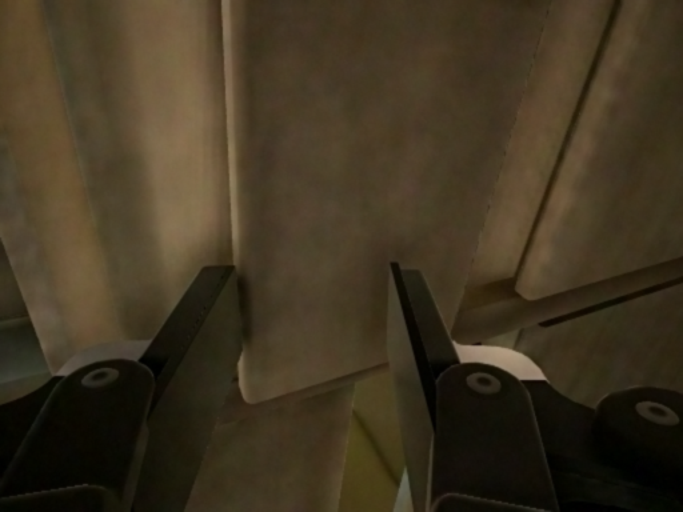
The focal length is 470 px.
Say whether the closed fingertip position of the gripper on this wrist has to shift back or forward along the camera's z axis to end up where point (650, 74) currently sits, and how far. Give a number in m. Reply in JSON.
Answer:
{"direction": "forward", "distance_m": 0.025}

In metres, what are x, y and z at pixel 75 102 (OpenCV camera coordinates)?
(-0.045, -0.026, 0.079)

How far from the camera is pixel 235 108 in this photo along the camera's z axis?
0.259ft

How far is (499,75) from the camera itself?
0.321 feet

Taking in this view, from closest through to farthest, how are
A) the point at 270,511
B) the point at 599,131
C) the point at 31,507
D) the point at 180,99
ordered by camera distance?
the point at 31,507 < the point at 180,99 < the point at 599,131 < the point at 270,511

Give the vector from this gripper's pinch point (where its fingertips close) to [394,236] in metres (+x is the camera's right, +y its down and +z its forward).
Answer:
(0.019, -0.016, 0.005)

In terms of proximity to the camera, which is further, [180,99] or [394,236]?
[394,236]

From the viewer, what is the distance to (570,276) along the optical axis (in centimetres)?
17.2

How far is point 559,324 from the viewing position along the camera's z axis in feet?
0.666

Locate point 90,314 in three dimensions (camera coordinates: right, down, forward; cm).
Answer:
(-5.0, 1.2, 9.4)

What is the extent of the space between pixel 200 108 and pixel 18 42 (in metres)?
0.030

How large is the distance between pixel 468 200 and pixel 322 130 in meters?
0.046

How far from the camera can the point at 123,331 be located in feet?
0.354

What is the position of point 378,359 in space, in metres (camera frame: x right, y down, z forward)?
(0.011, 0.030, 0.134)

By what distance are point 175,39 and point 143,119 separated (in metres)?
0.015

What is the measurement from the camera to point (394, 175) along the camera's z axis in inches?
3.94

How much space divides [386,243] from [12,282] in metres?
0.085

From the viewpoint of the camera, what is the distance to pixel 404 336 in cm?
7.6

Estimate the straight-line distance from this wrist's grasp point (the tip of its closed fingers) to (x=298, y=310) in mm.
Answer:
5

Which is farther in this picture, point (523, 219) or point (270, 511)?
point (270, 511)

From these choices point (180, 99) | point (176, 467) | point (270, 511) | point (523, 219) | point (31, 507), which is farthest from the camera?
point (270, 511)

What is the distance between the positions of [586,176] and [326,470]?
0.150 meters

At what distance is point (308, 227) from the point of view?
0.320 ft

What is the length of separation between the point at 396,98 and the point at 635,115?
9.0 centimetres

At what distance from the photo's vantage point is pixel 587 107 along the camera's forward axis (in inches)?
5.32

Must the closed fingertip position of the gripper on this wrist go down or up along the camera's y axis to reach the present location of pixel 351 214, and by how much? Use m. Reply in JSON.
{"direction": "up", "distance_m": 0.021}

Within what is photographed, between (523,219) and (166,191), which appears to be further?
(523,219)
